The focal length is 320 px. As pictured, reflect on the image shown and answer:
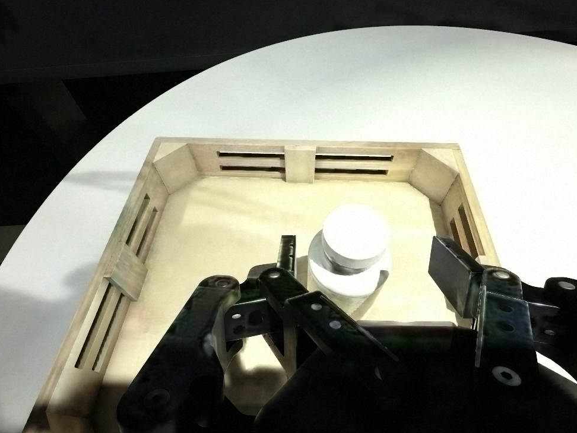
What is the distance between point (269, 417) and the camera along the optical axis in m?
0.068

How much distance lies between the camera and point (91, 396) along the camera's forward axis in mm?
231

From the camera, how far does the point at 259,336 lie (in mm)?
258

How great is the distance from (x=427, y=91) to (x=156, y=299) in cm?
42.1

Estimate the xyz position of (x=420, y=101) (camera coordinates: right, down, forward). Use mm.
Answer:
(175, -153, 430)

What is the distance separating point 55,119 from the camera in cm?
102.7

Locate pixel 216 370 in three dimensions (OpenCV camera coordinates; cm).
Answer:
(-1.7, 3.7, 7.7)

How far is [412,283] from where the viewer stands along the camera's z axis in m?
0.280

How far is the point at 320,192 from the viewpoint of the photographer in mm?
342

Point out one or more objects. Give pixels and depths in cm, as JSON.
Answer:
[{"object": "white lid", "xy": [351, 239], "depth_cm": 18.9}]

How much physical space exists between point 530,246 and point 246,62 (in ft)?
1.444

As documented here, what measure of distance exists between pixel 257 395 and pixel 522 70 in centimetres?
54.1

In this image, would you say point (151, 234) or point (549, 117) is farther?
point (549, 117)

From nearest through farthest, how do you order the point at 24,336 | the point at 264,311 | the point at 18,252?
the point at 264,311 → the point at 24,336 → the point at 18,252

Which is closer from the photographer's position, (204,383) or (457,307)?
(204,383)

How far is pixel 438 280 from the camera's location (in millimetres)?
153

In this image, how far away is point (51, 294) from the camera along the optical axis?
0.288 metres

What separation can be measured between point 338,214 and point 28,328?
0.274 meters
